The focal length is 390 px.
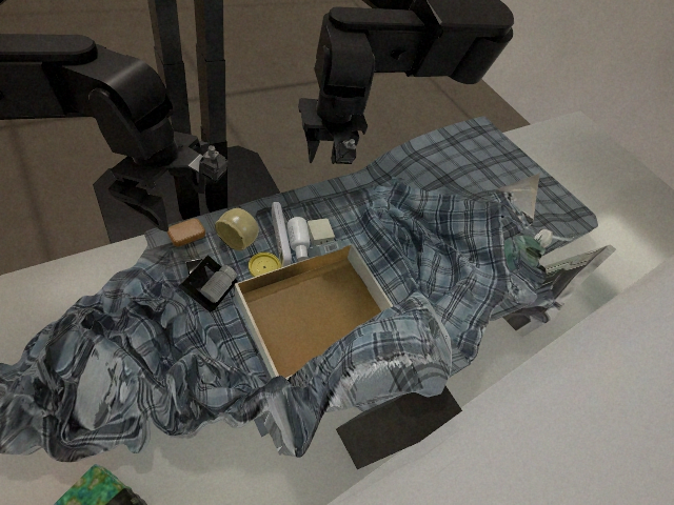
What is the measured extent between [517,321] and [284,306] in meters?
0.462

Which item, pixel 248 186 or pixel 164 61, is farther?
pixel 248 186

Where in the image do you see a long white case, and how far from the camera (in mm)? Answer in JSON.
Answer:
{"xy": [284, 256], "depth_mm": 718}

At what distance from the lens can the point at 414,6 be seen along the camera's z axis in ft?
1.989

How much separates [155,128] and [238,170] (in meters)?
1.096

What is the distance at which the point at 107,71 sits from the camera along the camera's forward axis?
420mm

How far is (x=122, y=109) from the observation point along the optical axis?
424 millimetres

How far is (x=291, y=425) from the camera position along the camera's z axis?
513 millimetres

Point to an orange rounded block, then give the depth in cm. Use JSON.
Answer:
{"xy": [179, 239], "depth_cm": 71.3}

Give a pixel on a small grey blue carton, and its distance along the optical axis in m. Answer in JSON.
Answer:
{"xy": [319, 248], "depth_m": 0.720}

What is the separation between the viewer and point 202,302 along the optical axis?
2.130ft

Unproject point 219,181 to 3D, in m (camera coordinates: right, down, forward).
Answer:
(-0.368, -0.223, 1.220)

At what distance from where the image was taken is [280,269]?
2.303 ft

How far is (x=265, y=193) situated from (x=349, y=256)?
80.2cm

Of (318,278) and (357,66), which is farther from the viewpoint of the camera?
(318,278)

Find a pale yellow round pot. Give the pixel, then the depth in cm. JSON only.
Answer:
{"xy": [238, 228], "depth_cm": 69.6}

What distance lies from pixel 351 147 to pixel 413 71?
0.202 metres

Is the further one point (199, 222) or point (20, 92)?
point (199, 222)

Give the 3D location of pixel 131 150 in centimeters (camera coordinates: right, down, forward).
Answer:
(-24.3, -12.0, 46.0)

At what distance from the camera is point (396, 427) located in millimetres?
464

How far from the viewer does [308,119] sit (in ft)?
1.930
